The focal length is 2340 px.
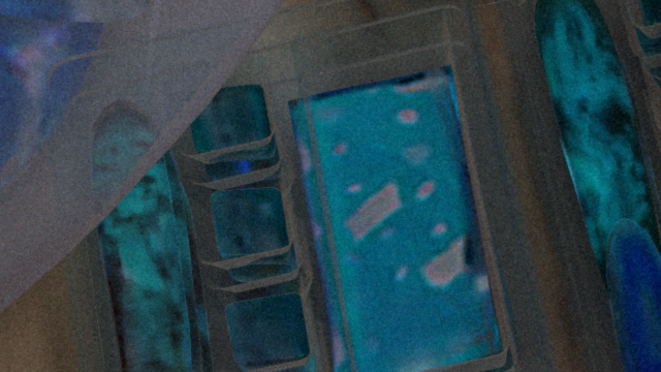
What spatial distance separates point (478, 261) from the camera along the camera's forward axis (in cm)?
54.4

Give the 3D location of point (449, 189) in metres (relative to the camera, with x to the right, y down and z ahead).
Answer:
(0.028, 0.001, 0.551)

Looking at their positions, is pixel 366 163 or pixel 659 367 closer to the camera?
pixel 659 367

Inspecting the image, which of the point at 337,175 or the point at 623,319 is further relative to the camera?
the point at 337,175

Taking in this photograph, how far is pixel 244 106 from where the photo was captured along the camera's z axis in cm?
57.4

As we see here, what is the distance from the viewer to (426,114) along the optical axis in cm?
56.3

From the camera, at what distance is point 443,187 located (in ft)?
1.811

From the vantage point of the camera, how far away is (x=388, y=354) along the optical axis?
544mm

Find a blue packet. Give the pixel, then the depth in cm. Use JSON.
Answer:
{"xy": [383, 205], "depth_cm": 55.6}

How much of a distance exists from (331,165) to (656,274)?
8.5 cm

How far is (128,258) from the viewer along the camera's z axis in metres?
0.553

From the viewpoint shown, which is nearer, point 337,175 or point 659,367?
point 659,367

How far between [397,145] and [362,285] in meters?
0.036

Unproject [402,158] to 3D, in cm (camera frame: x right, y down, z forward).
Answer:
(1.7, -0.7, 55.9)

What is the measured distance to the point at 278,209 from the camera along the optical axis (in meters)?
0.565

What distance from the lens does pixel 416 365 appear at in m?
0.543

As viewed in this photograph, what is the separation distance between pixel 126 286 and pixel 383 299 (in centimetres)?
6.0

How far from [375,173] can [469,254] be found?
0.108 feet
